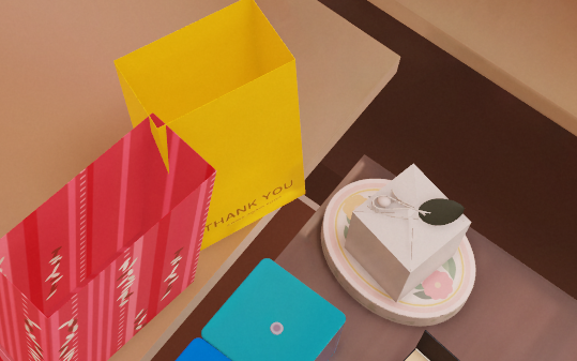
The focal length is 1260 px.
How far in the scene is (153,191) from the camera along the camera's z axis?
1.380 meters

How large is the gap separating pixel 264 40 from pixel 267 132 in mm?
99

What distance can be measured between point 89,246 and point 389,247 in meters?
0.338

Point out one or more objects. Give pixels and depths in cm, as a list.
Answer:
- white carton (429,221): 145.4 cm
- teal storage bin (259,342): 139.6 cm
- round floral disc (459,283): 154.1 cm
- yellow paper bag (251,78): 143.7 cm
- red gift bag (127,236): 147.0 cm

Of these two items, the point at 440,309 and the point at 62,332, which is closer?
the point at 62,332

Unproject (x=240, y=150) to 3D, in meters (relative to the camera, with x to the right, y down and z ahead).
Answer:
(-0.052, -0.032, 1.362)

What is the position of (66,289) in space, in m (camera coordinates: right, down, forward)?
(-0.251, 0.124, 1.437)

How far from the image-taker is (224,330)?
4.592 feet

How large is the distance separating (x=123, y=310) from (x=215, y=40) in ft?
0.985

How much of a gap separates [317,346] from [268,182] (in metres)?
0.198

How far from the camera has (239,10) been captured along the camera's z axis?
4.340 feet

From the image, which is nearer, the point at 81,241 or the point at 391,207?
the point at 81,241

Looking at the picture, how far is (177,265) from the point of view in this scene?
1.360 metres

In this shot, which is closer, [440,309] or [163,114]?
[163,114]

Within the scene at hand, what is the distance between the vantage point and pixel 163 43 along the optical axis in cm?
129.3

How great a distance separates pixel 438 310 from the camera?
152.3 cm

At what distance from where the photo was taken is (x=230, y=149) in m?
1.348

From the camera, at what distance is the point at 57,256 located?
4.369 ft
